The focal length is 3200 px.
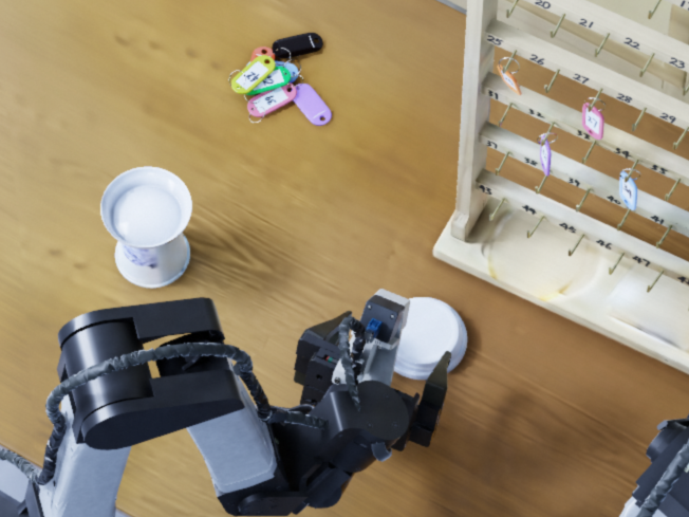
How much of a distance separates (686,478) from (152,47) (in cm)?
98.4

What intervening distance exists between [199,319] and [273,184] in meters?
0.53

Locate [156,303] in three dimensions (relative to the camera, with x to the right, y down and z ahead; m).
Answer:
(-0.145, 0.035, 2.479)

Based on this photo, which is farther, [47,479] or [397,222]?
[397,222]

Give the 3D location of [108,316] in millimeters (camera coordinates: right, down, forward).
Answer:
(-181, 45, 2462)

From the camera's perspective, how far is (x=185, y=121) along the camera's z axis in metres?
3.02

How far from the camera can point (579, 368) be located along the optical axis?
2.90 metres

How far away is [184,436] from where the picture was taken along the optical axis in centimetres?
287.7

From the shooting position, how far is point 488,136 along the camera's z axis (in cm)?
278.8

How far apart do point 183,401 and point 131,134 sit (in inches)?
24.57

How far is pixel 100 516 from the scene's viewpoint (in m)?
2.63

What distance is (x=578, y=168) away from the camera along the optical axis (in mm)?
2773

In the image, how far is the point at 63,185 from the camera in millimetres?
2994

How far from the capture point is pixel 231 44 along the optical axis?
120.56 inches

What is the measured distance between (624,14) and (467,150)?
255 millimetres

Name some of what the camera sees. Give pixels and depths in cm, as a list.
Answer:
- wooden key rack (655,282): 282.6 cm

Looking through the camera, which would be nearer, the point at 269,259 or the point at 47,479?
the point at 47,479
